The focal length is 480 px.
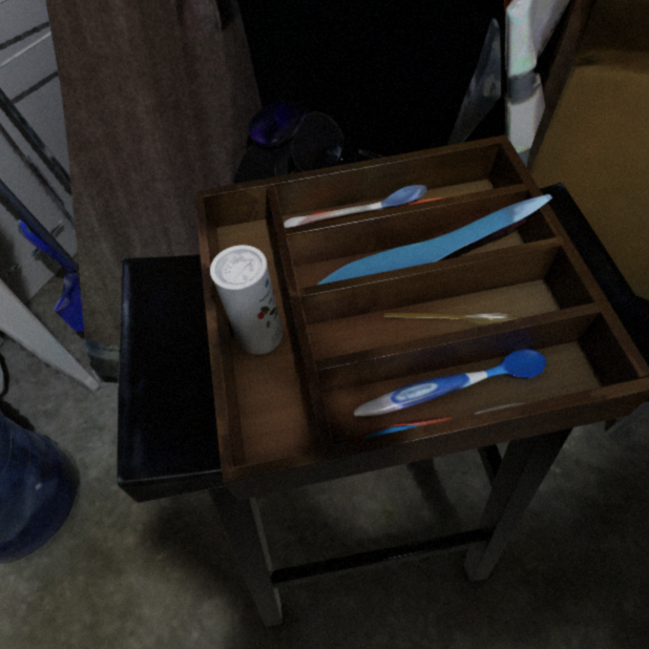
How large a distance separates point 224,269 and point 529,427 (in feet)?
0.822

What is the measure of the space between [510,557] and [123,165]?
1109 mm

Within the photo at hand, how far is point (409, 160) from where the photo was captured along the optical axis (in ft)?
1.596

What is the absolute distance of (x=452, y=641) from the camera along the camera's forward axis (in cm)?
83.4

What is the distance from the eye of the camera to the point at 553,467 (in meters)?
1.017

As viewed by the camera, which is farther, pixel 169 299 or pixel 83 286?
pixel 83 286

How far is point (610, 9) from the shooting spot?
0.506m

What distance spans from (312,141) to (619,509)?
96.0 cm

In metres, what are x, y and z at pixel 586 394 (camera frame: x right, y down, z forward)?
(0.182, 0.051, 0.330)

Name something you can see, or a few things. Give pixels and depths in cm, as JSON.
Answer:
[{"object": "black wooden stool", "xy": [162, 427], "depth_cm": 37.7}, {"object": "white can", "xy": [255, 331], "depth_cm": 38.6}, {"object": "blue spoon", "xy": [520, 362], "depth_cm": 39.2}]

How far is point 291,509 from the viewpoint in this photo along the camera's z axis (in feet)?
3.261

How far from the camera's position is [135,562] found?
37.26 inches

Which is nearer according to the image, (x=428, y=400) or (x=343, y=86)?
(x=428, y=400)

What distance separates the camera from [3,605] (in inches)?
35.91

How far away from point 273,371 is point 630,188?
547 millimetres

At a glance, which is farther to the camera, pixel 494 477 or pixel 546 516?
pixel 546 516

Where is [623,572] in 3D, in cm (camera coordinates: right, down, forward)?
(58.6, 49.2, 88.6)

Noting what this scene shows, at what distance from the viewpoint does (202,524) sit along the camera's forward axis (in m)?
0.985
